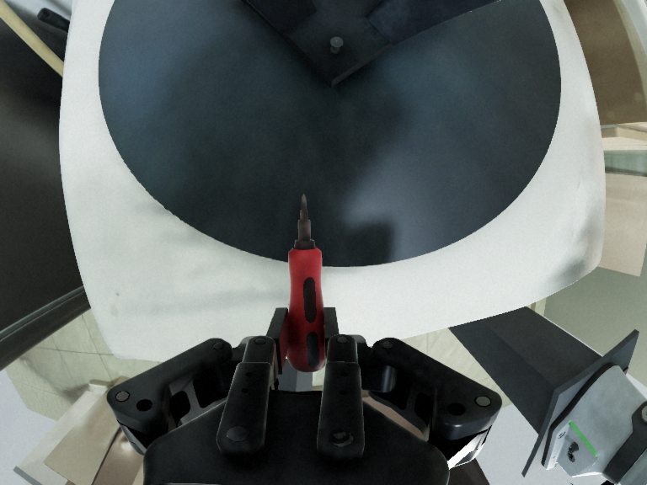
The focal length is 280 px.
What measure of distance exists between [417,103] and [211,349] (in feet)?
0.629

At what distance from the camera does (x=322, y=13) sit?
0.474 feet

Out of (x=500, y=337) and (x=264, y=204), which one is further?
(x=500, y=337)

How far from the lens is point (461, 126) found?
175 millimetres

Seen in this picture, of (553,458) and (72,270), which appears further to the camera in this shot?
(72,270)

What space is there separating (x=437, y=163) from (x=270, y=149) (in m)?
0.115

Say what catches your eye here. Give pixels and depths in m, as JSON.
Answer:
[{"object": "red screwdriver", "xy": [300, 335], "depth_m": 0.149}, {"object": "wooden stick", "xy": [59, 68], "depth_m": 0.270}]

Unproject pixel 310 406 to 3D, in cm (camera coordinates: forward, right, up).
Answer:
(7.7, -0.4, -5.1)

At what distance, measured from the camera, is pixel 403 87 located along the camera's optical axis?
16.9 centimetres

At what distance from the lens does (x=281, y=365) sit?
0.410ft

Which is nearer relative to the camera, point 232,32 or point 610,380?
point 232,32

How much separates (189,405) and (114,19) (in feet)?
0.990

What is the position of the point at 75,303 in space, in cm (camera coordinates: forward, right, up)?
(41.0, -51.2, -12.6)

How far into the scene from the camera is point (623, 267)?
0.585 metres

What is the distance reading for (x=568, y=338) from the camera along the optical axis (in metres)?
0.381

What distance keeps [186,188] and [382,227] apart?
140 mm

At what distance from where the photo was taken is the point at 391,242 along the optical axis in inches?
7.49

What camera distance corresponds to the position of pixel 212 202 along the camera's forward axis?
0.182m
